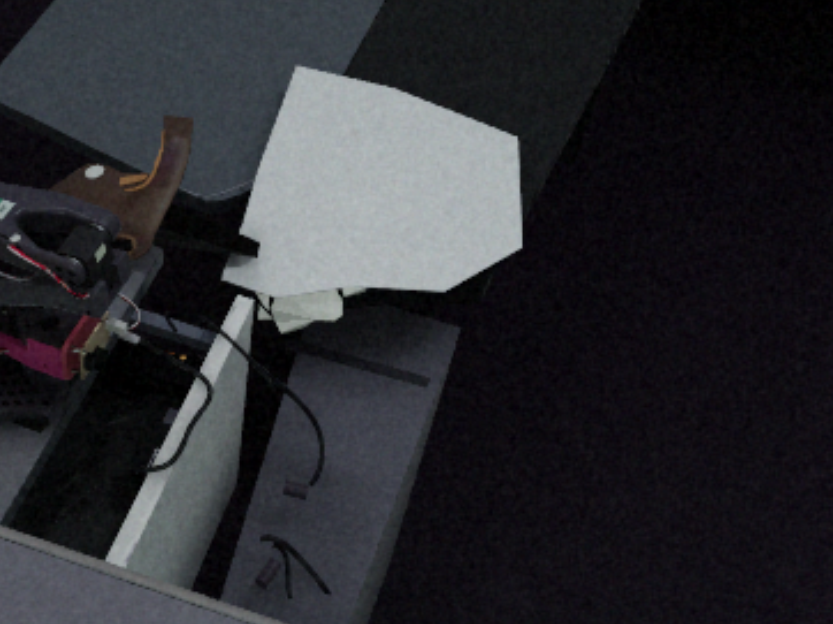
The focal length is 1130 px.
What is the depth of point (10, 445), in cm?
85.2
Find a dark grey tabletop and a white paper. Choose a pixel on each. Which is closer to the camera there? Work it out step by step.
Dark grey tabletop: at (498, 26), depth ≈ 152.4 cm
White paper: at (284, 309), depth ≈ 109.6 cm
Depths: 109.6 < 152.4
Closer to the camera: white paper
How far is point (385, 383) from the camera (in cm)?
117.2
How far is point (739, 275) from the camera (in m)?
2.142
